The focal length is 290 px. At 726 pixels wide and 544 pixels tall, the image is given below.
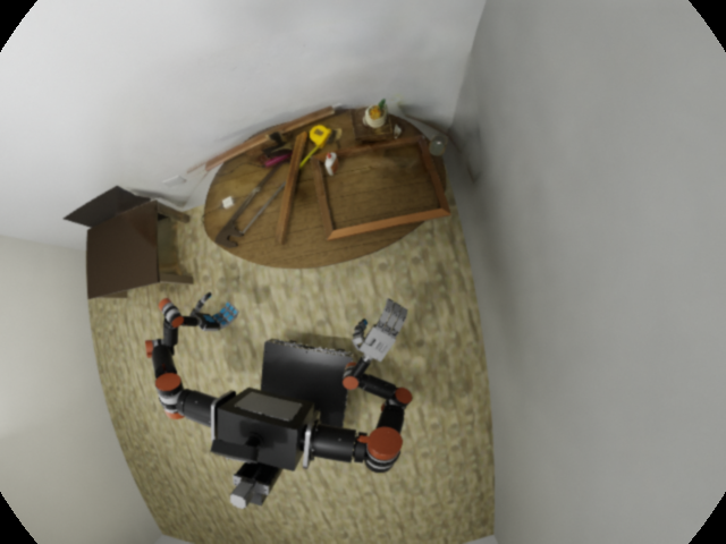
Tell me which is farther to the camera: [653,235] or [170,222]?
[170,222]

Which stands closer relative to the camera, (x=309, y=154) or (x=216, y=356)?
(x=309, y=154)

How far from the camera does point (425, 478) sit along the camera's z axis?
183.1 cm

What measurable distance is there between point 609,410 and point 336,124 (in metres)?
1.55

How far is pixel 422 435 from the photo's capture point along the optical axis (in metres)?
1.86

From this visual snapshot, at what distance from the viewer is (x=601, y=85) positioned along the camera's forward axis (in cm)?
41.2

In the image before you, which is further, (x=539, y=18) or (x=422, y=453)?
(x=422, y=453)

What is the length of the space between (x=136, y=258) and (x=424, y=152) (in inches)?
76.44

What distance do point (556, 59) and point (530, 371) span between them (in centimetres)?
124.3

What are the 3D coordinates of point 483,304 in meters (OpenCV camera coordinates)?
(0.793, 0.212, 1.802)

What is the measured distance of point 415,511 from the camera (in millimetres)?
1804

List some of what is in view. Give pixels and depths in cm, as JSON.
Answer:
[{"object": "cream pot", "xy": [373, 118], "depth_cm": 102.6}, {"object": "dark brown seat", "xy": [120, 229], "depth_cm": 163.8}, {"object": "hacksaw", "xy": [225, 235], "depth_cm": 122.9}, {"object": "yellow tape measure", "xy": [318, 138], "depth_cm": 121.9}, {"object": "long wooden strip", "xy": [318, 116], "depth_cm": 120.4}]

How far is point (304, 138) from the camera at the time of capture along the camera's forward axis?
121.1cm

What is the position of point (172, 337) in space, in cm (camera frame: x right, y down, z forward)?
(-88.8, 30.5, 114.5)

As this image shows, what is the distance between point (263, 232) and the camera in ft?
4.07

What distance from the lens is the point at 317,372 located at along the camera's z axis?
1.57 metres

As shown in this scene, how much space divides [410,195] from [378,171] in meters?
0.18

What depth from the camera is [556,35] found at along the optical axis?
47.1 cm
